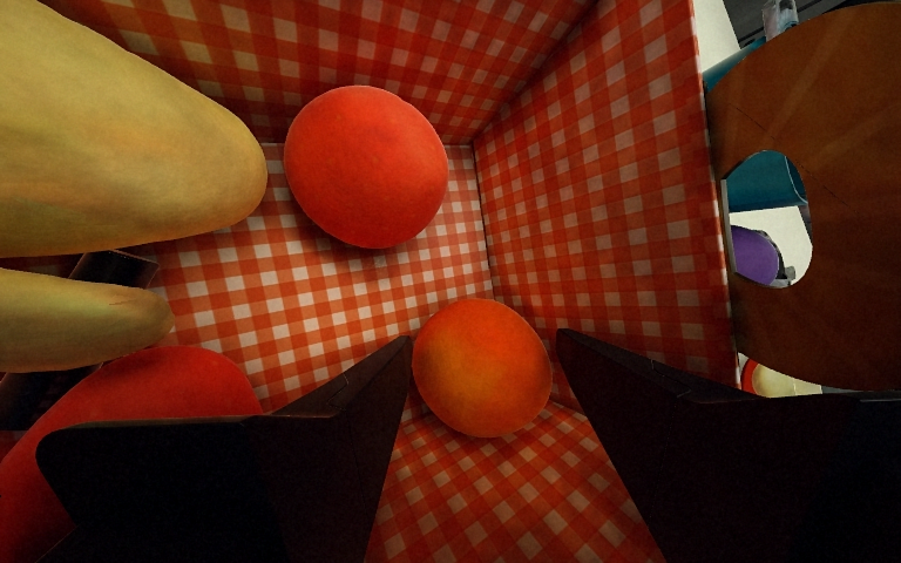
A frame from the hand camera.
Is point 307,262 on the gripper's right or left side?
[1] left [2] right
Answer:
1
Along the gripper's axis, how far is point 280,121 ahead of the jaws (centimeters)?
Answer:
1.2 centimeters
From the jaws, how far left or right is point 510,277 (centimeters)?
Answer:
Right 1.6 centimeters
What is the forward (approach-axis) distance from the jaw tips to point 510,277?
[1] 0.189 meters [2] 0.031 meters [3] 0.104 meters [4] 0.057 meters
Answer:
2
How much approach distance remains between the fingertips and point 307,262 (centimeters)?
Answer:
0.9 centimeters
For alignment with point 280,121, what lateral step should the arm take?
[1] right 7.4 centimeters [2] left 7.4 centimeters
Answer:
2
